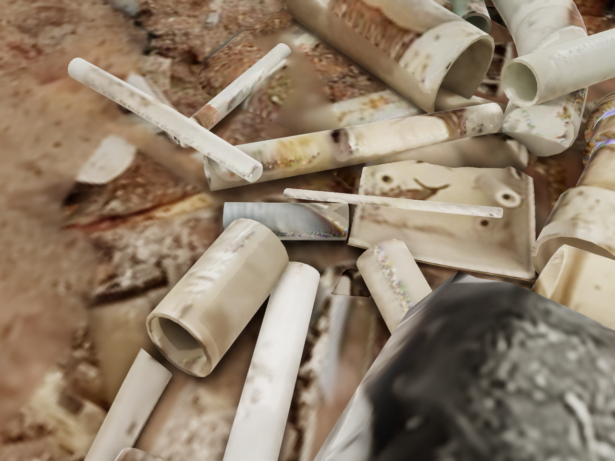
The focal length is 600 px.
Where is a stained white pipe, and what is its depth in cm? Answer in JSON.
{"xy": [455, 127], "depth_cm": 31.9}
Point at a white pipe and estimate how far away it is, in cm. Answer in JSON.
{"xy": [268, 423], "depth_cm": 21.1}
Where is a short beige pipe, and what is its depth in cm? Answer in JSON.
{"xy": [194, 308], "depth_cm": 22.3}
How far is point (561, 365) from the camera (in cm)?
14.0
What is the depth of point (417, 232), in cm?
28.7
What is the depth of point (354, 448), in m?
0.149
